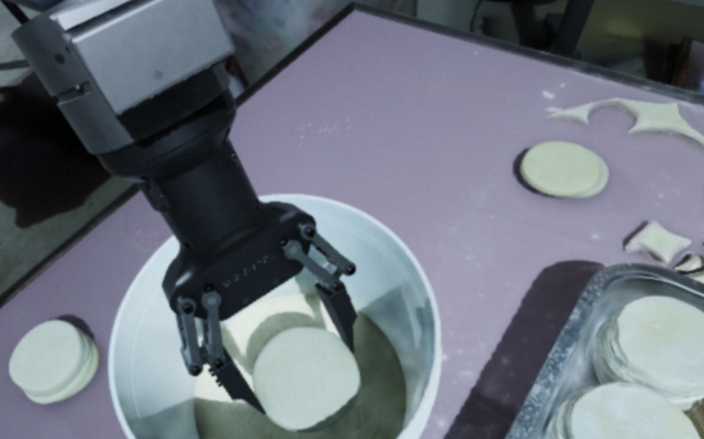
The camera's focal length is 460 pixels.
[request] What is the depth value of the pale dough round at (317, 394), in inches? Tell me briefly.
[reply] The camera sees the pale dough round at (317, 394) at a depth of 11.7 in.
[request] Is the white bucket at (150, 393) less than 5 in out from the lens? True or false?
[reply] false
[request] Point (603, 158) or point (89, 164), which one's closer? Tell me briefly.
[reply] Looking at point (89, 164) and point (603, 158), the camera sits closer to point (603, 158).
